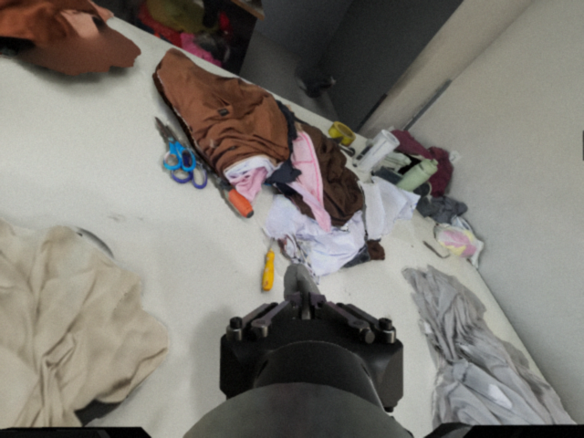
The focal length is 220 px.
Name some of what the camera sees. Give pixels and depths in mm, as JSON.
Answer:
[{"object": "pale lilac garment", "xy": [281, 226], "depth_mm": 523}, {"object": "white paper sheets", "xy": [387, 203], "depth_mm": 839}, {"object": "yellow tape", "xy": [339, 131], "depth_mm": 958}, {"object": "orange handled screwdriver", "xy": [243, 210], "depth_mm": 480}]

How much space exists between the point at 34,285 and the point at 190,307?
18.0 cm

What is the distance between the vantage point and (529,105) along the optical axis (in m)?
0.933

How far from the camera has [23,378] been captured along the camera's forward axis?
201 millimetres

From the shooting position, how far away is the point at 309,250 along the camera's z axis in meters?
0.518

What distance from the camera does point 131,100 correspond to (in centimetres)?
53.0

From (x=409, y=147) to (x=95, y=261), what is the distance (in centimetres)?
116.1

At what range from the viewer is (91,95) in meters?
0.482

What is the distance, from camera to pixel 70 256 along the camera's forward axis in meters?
0.284

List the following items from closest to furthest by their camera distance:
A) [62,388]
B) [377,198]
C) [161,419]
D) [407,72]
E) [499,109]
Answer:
1. [62,388]
2. [161,419]
3. [377,198]
4. [499,109]
5. [407,72]

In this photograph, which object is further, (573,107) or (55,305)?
(573,107)

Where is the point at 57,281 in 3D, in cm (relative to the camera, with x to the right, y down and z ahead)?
(-28.1, 7.5, 26.3)

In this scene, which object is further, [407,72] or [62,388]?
[407,72]

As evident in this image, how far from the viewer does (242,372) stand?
0.098 m

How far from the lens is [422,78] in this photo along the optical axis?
1.196 metres

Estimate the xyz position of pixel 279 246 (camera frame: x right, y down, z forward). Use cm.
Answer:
(-2.8, 6.4, 50.8)

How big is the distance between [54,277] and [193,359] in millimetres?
204

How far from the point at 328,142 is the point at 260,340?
0.637 m
